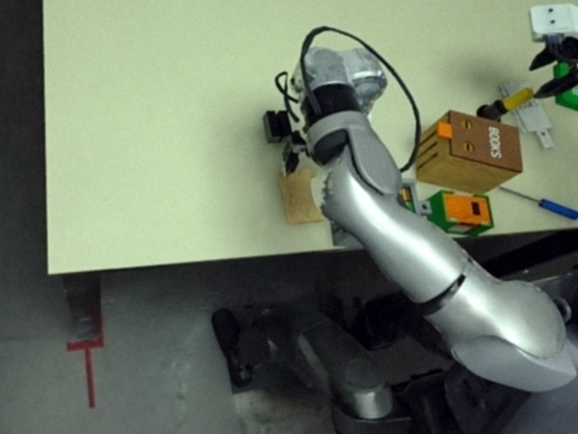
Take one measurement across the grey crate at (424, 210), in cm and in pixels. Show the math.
True size ~ 6.0 cm
Opposite edges: (406, 178), (426, 216)
Apparent size = sqrt((426 - 406)**2 + (216 - 178)**2) = 43 px
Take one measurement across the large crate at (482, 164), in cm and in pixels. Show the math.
True size ~ 12.1 cm
Opposite edges: (463, 191), (480, 117)
Apparent size = sqrt((480 - 463)**2 + (191 - 117)**2) = 76 px
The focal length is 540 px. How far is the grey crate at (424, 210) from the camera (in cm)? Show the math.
Depth = focal length * true size / apparent size = 540 * 6.0 / 43 = 75.3 cm
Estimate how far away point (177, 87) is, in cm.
80.9
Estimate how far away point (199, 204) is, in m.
0.742
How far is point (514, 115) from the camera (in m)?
0.944
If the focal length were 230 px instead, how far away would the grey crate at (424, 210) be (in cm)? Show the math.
Depth = focal length * true size / apparent size = 230 * 6.0 / 43 = 32.1 cm
